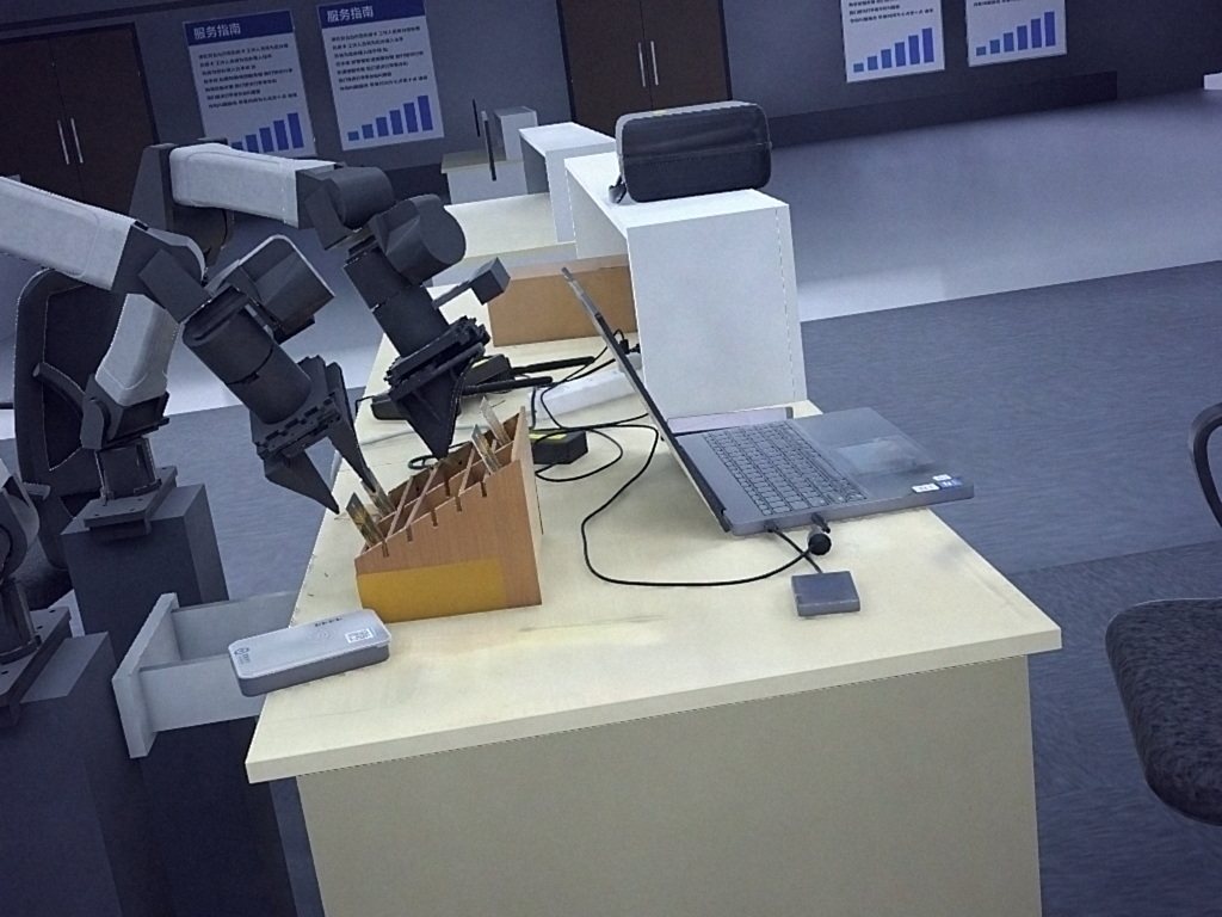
Q: The black carrying case width?
A: approx. 0.22 m
Q: How far is the flat box @ x=343, y=651 from where the picture was taken?
A: approx. 1.15 m
Q: Please tell me whether the black carrying case or the grey laptop @ x=808, y=456 is farther from the camera.
A: the black carrying case
